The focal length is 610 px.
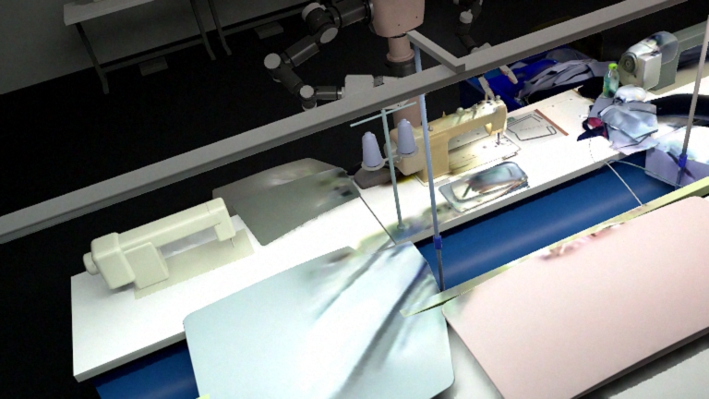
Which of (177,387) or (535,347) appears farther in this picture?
(177,387)

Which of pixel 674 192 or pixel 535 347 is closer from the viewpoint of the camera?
pixel 535 347

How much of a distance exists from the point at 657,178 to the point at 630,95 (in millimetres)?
394

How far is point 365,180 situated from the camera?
2.57 meters

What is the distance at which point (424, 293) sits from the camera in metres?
2.07

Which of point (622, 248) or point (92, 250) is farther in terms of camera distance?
point (92, 250)

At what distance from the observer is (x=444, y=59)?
5.179 feet

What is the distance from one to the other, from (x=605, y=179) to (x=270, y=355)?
62.76 inches

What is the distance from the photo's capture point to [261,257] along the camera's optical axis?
2353 millimetres

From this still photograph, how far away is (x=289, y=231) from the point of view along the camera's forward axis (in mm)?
2431

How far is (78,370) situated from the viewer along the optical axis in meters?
2.05

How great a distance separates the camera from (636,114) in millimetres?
2593

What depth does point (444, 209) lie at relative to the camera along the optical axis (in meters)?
2.40

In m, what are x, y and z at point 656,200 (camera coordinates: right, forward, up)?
(1.103, 2.219, -0.005)

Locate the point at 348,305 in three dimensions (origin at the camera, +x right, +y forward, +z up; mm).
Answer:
(-20, 2042, -355)

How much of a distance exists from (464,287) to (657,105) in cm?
132.3

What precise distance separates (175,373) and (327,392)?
2.346 ft
